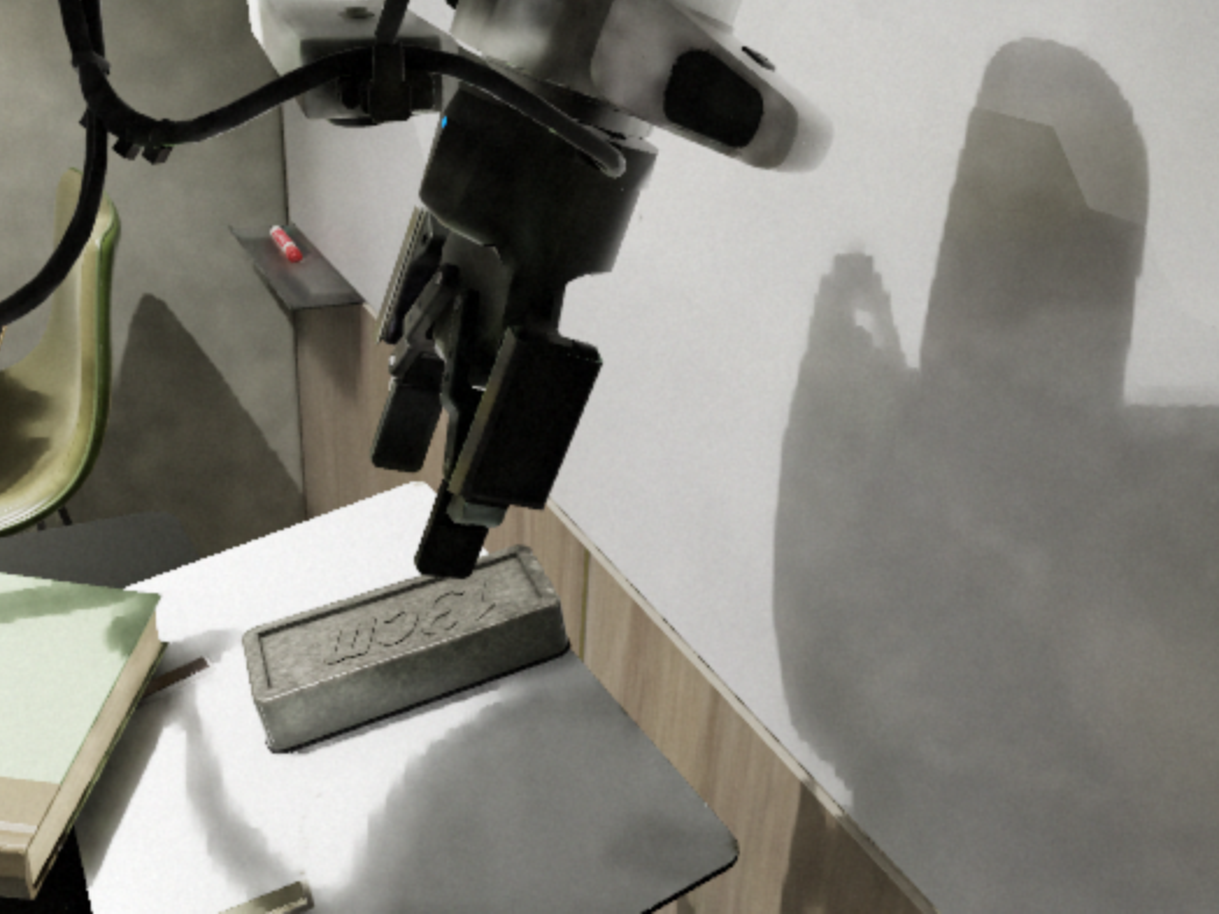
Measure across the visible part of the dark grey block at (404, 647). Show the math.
True size ≈ 12.5 cm
Edges: (251, 696), (560, 598)
Size in the image = √((560 − 251)² + (696 − 598)²) = 324 px
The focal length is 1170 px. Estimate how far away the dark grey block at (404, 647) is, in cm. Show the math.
Depth = focal length × true size ÷ size in the image = 1170 × 12.5 ÷ 324 = 45.1 cm
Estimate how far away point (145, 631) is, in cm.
49.5
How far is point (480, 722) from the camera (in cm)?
46.5
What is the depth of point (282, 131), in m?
1.580
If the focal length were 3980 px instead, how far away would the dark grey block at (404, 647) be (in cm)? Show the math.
Depth = focal length × true size ÷ size in the image = 3980 × 12.5 ÷ 324 = 153.5 cm
